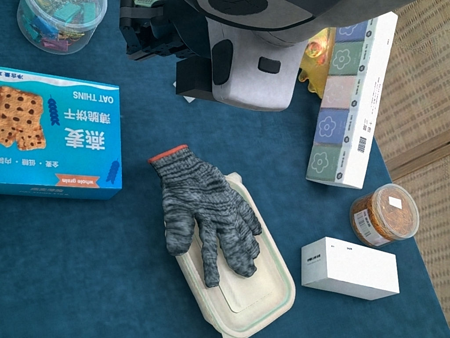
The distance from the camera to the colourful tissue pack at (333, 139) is 80.6 centimeters.
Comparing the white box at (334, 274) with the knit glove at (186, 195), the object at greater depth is the white box.
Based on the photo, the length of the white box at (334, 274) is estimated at 13.9 centimeters.
